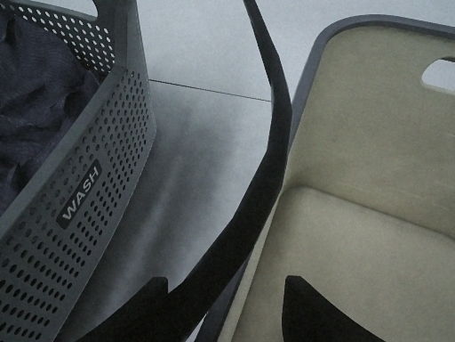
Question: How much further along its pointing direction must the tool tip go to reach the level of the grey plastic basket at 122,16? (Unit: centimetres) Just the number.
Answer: 14.6

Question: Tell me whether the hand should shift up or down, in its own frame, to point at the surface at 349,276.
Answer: down

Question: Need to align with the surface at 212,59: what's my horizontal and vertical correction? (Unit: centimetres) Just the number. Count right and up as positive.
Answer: -2.0, +14.2

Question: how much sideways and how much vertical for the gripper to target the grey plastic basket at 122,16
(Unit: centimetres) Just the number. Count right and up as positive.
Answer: -7.7, +13.7

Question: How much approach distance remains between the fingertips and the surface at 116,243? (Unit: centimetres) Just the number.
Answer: 20.5

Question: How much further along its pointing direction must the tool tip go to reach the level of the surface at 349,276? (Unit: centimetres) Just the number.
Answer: 18.7

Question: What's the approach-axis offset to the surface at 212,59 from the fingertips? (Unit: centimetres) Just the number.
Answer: 42.5

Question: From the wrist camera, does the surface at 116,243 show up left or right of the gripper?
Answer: left

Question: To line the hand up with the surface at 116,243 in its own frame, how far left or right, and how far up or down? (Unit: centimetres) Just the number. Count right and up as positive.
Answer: -11.6, -7.3

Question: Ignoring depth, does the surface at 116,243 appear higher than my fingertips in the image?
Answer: yes

